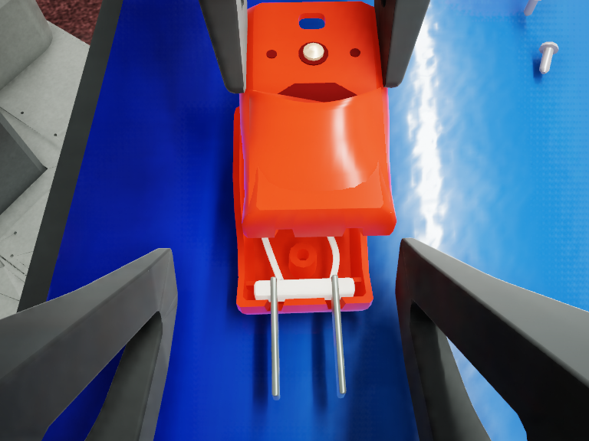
The red plug cover at (287, 112) is how far from the camera? Say it as you would aloud.
One hundred one millimetres.
Say the depth of the small metal screw at (553, 48). Say it as you would aloud.
One hundred fifty-two millimetres.
From this vantage point, how far off is the spot at (52, 171)? Say it as you would aloud.
Seven hundred twenty-nine millimetres.
